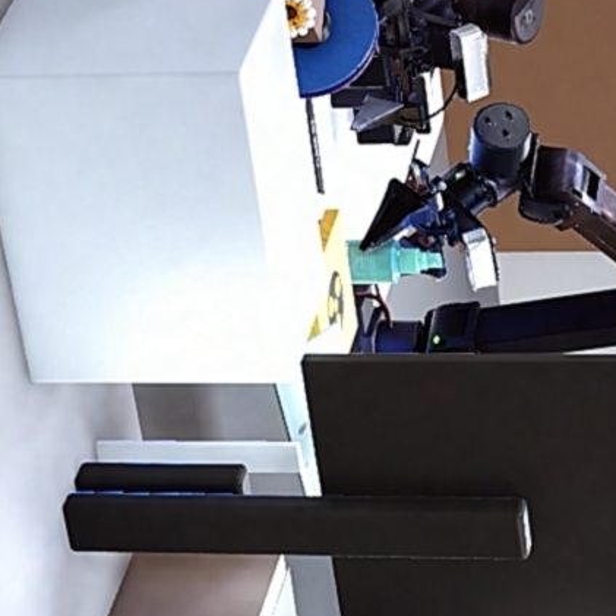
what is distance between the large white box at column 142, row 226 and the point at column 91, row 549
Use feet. 1 ft
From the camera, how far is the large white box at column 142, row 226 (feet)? 9 ft
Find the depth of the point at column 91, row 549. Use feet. 9 ft
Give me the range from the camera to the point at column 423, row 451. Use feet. 9 ft
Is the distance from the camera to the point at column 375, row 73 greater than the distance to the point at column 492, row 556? yes
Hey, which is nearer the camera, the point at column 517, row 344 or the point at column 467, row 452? the point at column 467, row 452
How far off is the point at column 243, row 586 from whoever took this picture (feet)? 10 ft
